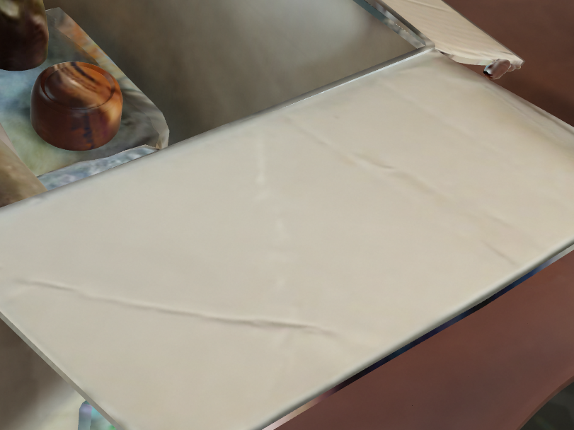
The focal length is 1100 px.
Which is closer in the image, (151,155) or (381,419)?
(151,155)

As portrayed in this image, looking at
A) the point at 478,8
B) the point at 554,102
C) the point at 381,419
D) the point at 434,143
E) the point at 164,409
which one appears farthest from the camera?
the point at 478,8

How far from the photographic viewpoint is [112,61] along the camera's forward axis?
2.955ft

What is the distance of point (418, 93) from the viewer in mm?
600

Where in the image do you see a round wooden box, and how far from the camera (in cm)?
[64, 90], 79.7 cm

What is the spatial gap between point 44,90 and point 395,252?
1.302 ft

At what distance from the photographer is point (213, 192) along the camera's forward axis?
512 millimetres

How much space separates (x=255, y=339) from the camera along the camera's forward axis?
1.444ft

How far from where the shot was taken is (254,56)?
781mm

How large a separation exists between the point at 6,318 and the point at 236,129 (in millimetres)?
171

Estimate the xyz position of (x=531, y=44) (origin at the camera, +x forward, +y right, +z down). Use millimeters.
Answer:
(1216, 268, -187)

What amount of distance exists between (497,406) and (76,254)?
0.481m

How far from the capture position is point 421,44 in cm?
64.4

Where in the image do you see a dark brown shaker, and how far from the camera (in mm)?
(5, 44), 839 mm

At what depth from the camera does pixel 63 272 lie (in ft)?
1.505

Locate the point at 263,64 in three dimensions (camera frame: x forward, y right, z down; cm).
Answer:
(77.5, -1.6, -10.6)

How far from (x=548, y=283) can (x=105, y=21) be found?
442 mm

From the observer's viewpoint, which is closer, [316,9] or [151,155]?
[151,155]

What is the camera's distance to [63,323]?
1.432 feet
